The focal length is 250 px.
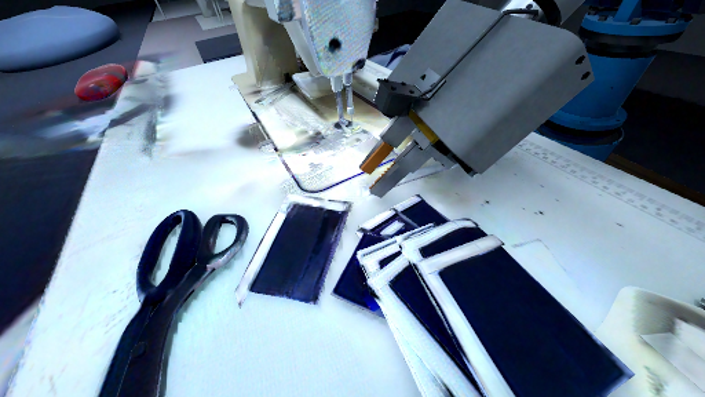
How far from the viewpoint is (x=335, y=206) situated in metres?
0.253

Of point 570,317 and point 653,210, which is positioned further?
point 653,210

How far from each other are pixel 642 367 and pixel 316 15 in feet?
1.053

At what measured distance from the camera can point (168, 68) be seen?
0.696 m

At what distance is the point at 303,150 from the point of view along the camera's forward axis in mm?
335

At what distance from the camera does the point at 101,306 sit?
0.669 feet

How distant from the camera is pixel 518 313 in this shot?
0.152 metres

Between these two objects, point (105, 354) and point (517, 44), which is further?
point (105, 354)

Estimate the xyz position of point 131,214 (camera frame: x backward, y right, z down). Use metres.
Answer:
(-0.279, -0.247, 0.018)

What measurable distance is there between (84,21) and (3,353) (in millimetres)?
1382

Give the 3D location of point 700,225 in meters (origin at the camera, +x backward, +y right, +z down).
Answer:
(-0.205, 0.284, 0.022)

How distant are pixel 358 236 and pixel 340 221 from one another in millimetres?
26

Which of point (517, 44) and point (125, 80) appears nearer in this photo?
point (517, 44)

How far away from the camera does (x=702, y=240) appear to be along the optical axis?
196 millimetres

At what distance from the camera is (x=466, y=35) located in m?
0.187

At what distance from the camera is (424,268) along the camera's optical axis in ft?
0.584

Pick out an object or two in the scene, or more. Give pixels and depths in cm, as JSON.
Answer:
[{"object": "black scissors", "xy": [142, 365], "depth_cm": 16.2}, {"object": "white block", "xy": [691, 367], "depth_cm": 12.9}, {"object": "sewing machine", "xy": [325, 47], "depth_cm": 23.2}]

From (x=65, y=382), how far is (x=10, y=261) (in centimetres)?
20.7
